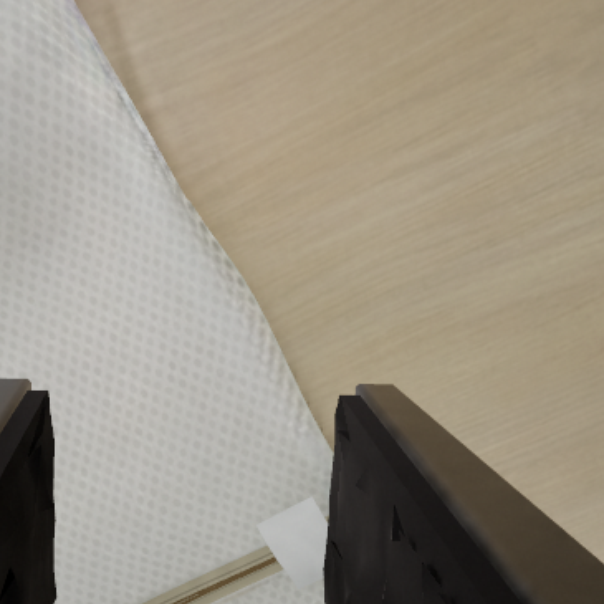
Of the surface at (19, 530) and the surface at (166, 267), the one in front from the camera's view is the surface at (19, 530).
Of the surface at (153, 217) and the surface at (378, 575), the one in front from the camera's view is the surface at (378, 575).
Of the surface at (22, 586) and the surface at (220, 341), the one in front from the camera's view is the surface at (22, 586).
